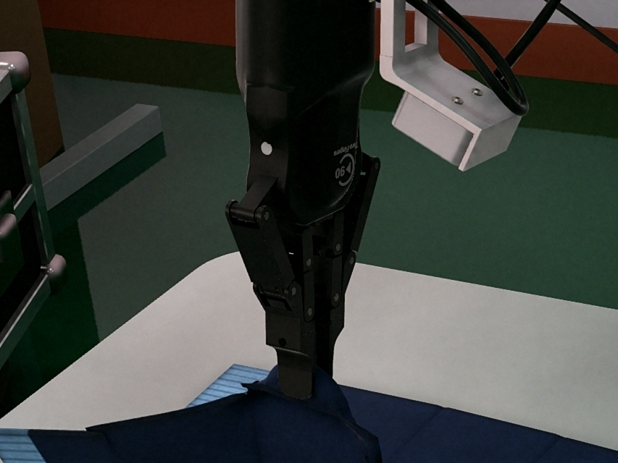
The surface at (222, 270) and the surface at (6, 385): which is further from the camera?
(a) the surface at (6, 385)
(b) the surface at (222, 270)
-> a
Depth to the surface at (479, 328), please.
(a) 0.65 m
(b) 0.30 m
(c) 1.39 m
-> c
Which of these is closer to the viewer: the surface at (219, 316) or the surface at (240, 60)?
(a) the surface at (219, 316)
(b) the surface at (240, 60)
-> b
